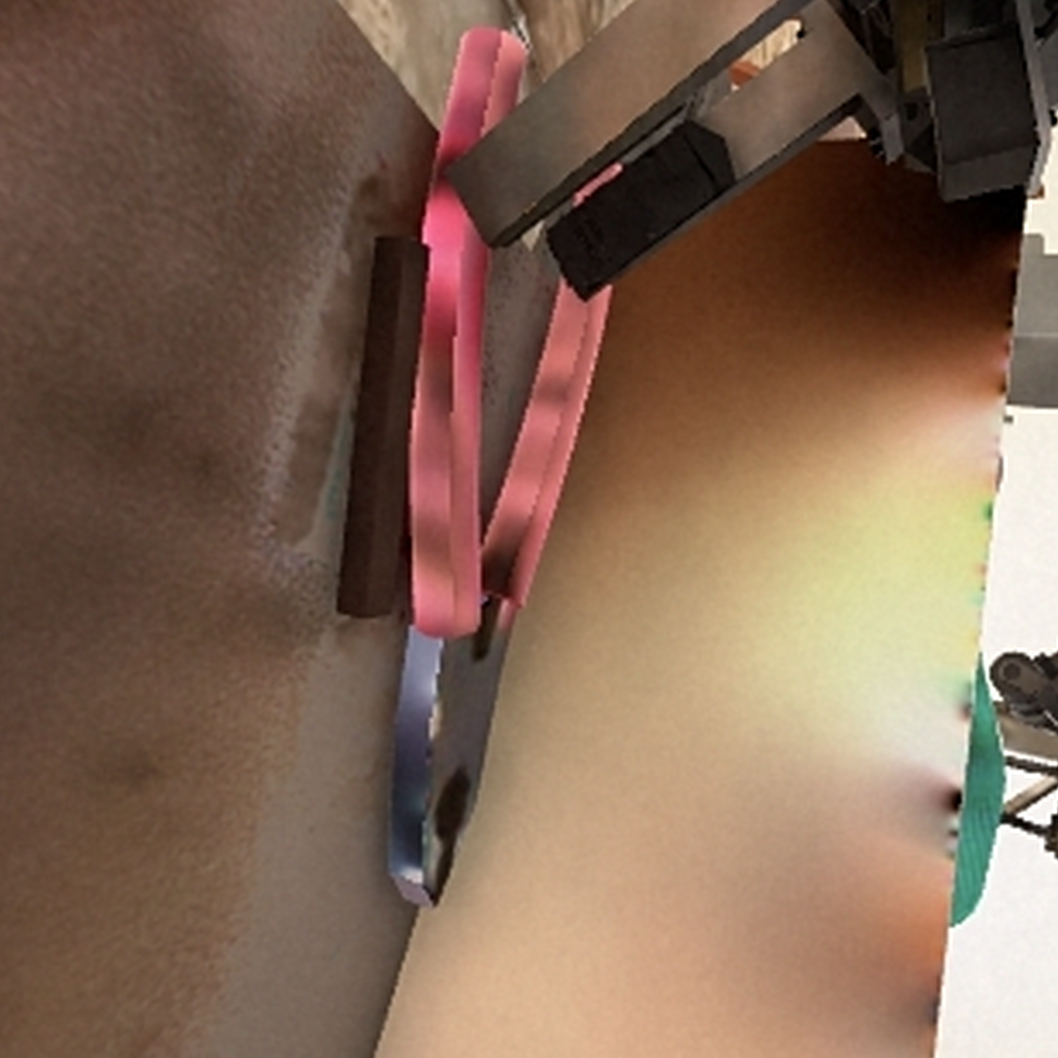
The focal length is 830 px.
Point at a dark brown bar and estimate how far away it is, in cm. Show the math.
Position in the image: (372, 496)
Edges: (363, 617), (404, 237)
Size in pixels = √((404 - 363)² + (617 - 237)²) = 382 px
Real size ≈ 8.1 cm
Distance = focal length × real size / size in pixels = 830 × 8.1 / 382 = 17.6 cm
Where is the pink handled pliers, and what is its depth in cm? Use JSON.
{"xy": [444, 716], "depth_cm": 20.1}
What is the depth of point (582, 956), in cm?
20.1
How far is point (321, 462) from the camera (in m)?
0.173
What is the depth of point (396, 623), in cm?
20.1
